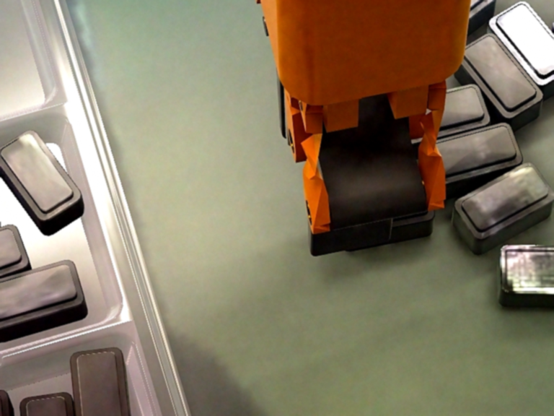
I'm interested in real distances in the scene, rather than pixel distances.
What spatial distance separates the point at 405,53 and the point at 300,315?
0.176 meters

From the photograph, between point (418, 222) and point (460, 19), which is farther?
point (418, 222)

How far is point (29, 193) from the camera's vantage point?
579mm

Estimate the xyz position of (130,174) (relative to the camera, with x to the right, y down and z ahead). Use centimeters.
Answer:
(-4.3, -1.0, 60.3)

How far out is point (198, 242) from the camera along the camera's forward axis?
0.593m

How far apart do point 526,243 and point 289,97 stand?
14.4 centimetres

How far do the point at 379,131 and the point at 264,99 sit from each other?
0.135 m

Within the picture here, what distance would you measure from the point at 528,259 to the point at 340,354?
0.059 meters

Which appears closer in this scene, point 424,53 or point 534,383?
point 424,53

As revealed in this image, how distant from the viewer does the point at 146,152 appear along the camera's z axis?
0.606 m

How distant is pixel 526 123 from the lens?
60.5 cm

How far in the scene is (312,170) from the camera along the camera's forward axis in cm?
46.3

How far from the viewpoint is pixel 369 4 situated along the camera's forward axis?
0.399 meters

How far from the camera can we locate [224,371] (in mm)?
576

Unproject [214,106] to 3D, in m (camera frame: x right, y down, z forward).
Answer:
(-0.018, -0.030, 0.612)

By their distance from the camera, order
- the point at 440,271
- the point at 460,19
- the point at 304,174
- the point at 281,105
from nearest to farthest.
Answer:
the point at 460,19, the point at 304,174, the point at 281,105, the point at 440,271

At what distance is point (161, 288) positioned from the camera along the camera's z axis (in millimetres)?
587
